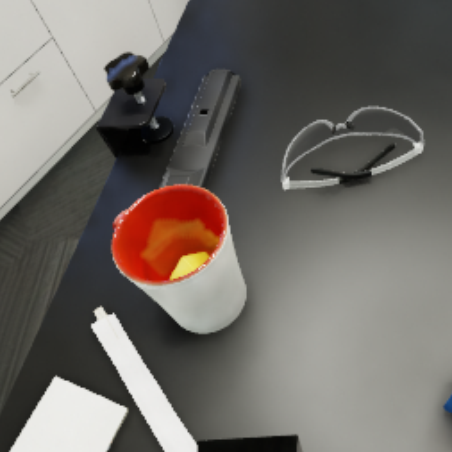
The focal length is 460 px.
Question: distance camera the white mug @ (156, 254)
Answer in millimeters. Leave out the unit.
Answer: 398

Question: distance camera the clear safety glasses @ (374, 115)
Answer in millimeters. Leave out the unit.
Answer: 467

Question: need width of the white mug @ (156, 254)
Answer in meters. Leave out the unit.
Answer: 0.083

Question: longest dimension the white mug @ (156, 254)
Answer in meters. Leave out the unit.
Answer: 0.126

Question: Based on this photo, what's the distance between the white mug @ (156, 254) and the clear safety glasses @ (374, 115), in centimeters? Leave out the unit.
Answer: 26.3

